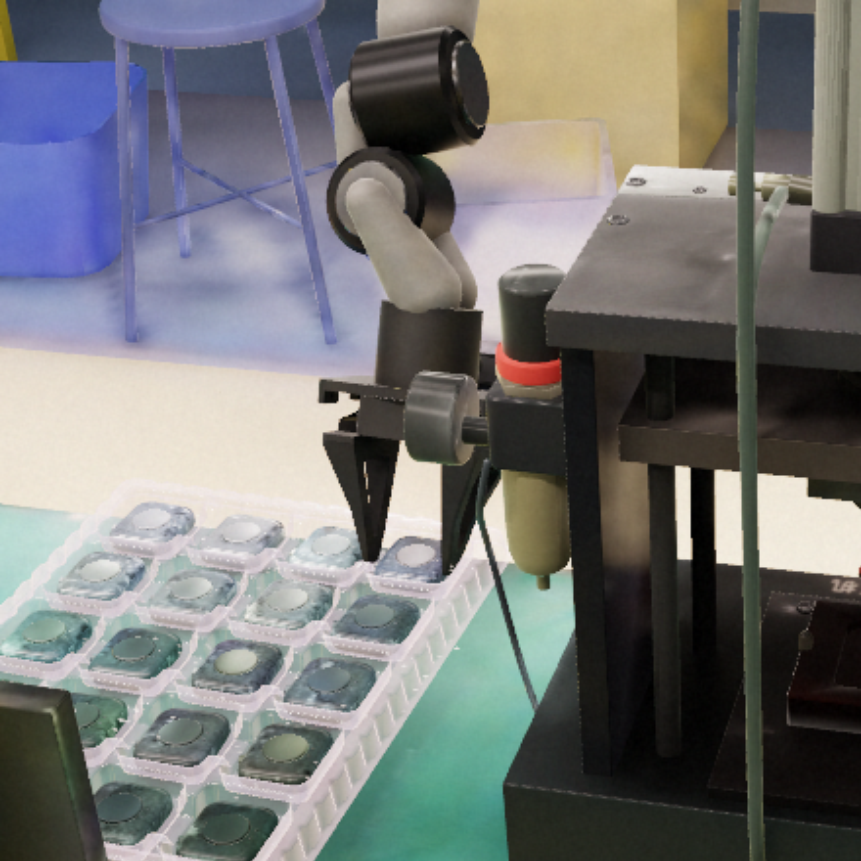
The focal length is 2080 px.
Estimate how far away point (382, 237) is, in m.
1.100
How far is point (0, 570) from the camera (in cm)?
119.1
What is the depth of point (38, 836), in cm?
92.8
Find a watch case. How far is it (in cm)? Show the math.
Pixel: (204, 595)
Endpoints: (158, 591), (236, 591)
Size in the image = 236 - 158 = 78 px
Actual size ~ 4.2 cm
Distance = focal length * actual size / size in the image = 2080 * 4.2 / 78 = 112.0 cm
